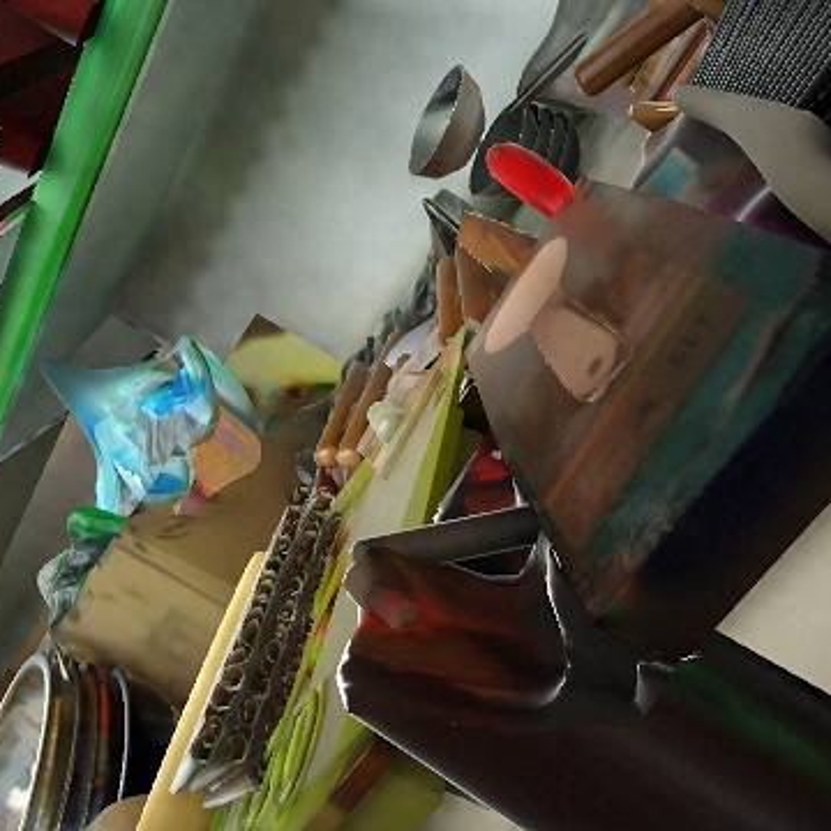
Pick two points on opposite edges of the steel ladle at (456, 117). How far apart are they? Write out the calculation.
Real span ~ 8.0 cm
Endpoints: (427, 177), (475, 80)
Apparent span = sqrt((475 - 427)**2 + (177 - 80)**2) = 108 px
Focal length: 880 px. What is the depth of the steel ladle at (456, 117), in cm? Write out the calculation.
Depth = focal length * real span / apparent span = 880 * 8.0 / 108 = 65.2 cm
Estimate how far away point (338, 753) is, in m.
0.336
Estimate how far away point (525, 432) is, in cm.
34.8
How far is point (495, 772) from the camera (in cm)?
30.4
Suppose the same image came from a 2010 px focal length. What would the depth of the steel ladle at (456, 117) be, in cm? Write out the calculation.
Depth = focal length * real span / apparent span = 2010 * 8.0 / 108 = 148.9 cm
